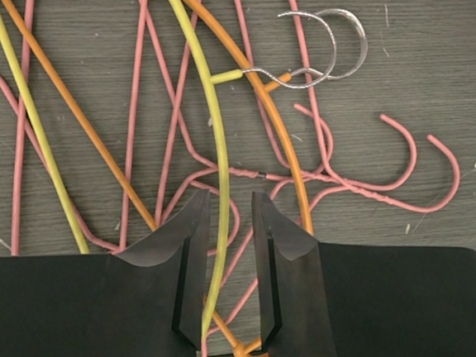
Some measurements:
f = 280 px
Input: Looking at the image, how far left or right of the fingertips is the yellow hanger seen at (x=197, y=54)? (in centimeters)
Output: Estimate: 2.0 centimeters to the left.
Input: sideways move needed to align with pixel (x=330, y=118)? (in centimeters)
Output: 7.5 centimeters to the right, roughly.
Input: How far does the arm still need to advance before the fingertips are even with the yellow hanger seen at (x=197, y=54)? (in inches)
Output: Roughly 3.1 inches.
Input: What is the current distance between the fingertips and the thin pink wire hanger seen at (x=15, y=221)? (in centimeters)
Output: Around 15.7 centimeters to the thin pink wire hanger seen at (x=15, y=221).
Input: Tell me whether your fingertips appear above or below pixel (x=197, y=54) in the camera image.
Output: In the camera image, the fingertips are below pixel (x=197, y=54).
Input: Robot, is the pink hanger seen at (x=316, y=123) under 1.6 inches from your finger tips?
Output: no
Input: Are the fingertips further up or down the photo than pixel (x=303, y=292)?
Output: In the photo, the fingertips appear further up.
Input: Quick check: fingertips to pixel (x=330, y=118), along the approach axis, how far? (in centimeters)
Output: Pixel (x=330, y=118): 8.0 centimeters.
